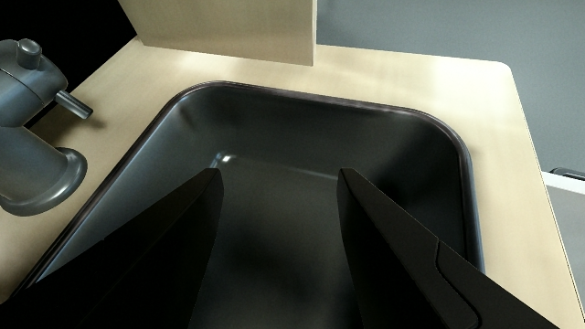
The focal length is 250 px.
1. How long would a straight line from the point at (119, 147) to the point at (273, 271) be?
[1] 1.6 inches
[2] 3.0 inches
[3] 5.7 inches
[3]
2. Can you tell how far the point at (273, 271) is from the camera?
[1] 7.5 inches
[2] 16.5 inches
[1]
3. From the camera's point of view, is the point at (464, 299) or the point at (203, 88) farther away?
[1] the point at (203, 88)
[2] the point at (464, 299)
[1]
4. i need the depth for the point at (119, 147)
[1] 6.7 inches
[2] 11.6 inches
[1]
5. Depth to the point at (198, 196), please.
[1] 4.4 inches
[2] 8.2 inches
[3] 2.4 inches
[4] 1.3 inches
[3]
6. Say the depth of the point at (209, 208).
[1] 2.6 inches
[2] 1.2 inches
[3] 0.5 inches
[4] 0.2 inches
[1]
